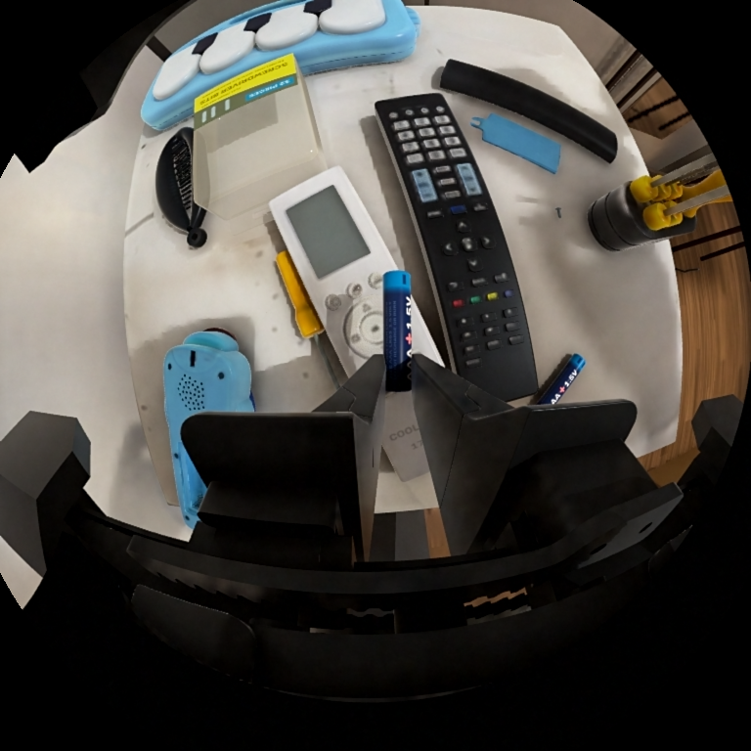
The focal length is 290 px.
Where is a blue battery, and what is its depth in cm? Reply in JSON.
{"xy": [399, 351], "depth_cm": 10.5}
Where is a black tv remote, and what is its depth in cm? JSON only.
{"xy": [442, 181], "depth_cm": 13.8}
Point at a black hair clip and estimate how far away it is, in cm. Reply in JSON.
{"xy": [177, 149], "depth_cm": 15.6}
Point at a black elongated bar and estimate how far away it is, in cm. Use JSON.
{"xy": [522, 96], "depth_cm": 12.7}
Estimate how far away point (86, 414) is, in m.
0.18
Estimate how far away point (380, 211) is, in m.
0.16
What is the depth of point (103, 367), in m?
0.20
